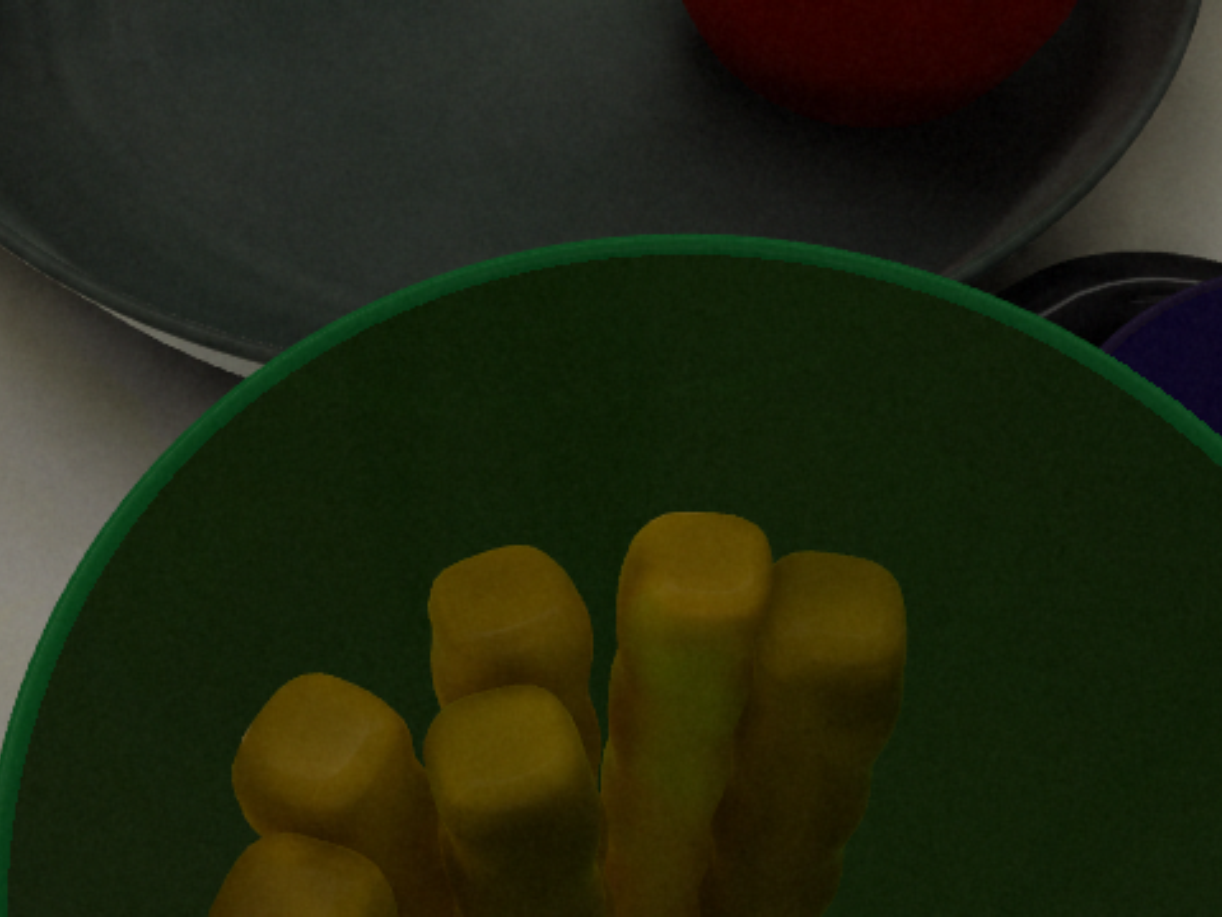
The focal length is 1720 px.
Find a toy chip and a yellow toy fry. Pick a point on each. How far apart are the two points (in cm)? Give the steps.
Toy chip: at (512, 757), depth ≈ 11.7 cm
Yellow toy fry: at (846, 655), depth ≈ 12.1 cm
Difference across the image ≈ 2.4 cm
Depth difference = 12.1 - 11.7 = 0.4 cm
Straight-line distance = √(difference across the image² + depth difference²) = √(2.4² + 0.4²) = 2.4 cm
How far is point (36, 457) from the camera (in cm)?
28.5
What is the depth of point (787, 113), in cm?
31.9
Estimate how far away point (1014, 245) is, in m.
0.26
